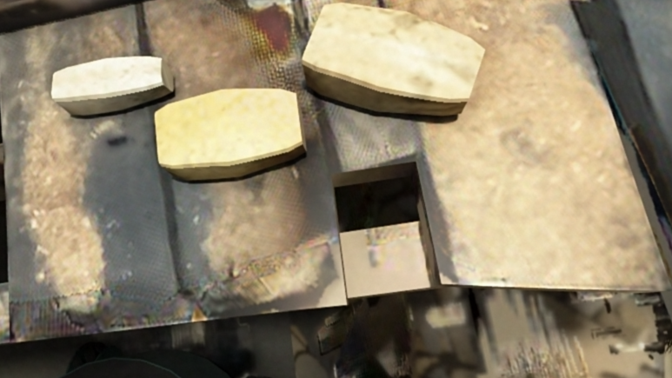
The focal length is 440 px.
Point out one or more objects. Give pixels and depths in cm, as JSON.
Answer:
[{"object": "yellow offcut block", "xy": [247, 144], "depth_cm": 21.2}, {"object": "small pale offcut", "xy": [134, 74], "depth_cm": 23.2}, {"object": "beige offcut block", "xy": [437, 70], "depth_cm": 21.3}]

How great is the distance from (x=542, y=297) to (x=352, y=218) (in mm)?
370

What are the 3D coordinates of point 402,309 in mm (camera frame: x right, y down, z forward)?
(114, 220, 806)

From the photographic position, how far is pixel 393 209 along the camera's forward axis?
2.731ft

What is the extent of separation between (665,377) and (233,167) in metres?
0.849

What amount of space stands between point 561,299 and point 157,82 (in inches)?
28.43

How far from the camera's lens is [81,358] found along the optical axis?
0.991m

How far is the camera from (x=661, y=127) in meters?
0.231

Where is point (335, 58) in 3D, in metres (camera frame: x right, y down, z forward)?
(-0.002, -0.061, 0.217)

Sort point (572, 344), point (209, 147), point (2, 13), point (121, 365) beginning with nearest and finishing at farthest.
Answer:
point (209, 147)
point (2, 13)
point (572, 344)
point (121, 365)

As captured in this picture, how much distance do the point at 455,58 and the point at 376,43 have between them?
0.036m

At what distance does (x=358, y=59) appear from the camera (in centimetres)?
21.6

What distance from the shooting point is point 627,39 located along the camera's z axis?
24.4 centimetres

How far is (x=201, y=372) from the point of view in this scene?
3.004 feet

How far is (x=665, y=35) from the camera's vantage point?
24.4 cm

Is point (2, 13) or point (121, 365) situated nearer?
point (2, 13)

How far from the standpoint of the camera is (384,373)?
0.831 metres

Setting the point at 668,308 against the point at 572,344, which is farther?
the point at 572,344
